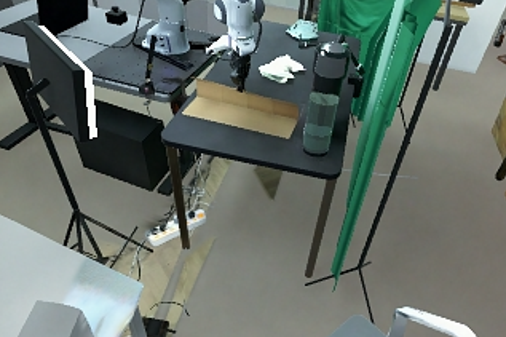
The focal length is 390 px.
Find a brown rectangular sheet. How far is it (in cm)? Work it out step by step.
Pixel: (254, 112)
Opposite edges: (196, 97), (298, 121)
Apparent span = sqrt((298 - 196)**2 + (121 - 97)**2) = 105 px
Physical span ~ 45.1 cm
Distance from the camera = focal length * physical span / apparent span = 390 * 45.1 / 105 = 167.5 cm
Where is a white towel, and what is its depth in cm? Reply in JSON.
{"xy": [272, 69], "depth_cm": 187.1}
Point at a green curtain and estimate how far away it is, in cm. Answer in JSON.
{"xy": [379, 122], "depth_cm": 124.0}
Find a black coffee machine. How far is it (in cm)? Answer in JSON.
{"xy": [324, 77], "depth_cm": 130.9}
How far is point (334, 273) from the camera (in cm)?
179.2
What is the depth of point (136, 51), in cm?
187.1
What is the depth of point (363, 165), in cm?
137.3
